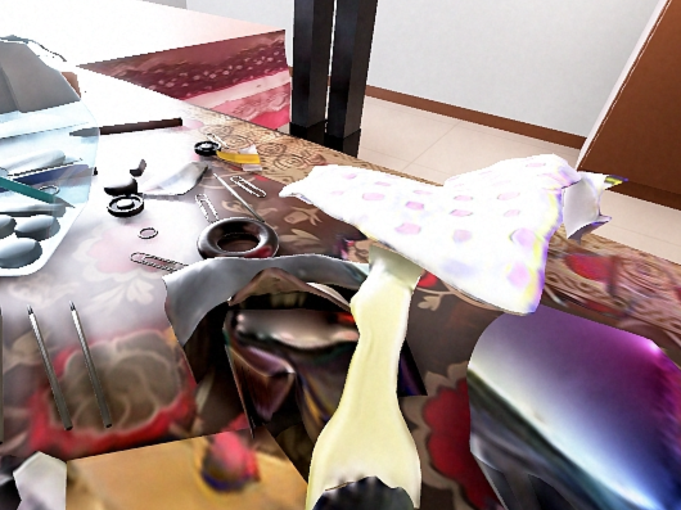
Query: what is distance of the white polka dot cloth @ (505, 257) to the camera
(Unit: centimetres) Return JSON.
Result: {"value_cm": 15.7}
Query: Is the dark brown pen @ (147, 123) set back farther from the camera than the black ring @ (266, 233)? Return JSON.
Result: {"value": true}
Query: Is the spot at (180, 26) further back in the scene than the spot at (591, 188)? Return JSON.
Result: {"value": true}
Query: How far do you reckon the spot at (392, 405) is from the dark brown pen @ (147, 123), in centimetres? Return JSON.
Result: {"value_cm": 40.6}
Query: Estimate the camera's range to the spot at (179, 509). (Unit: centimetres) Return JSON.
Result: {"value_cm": 13.7}
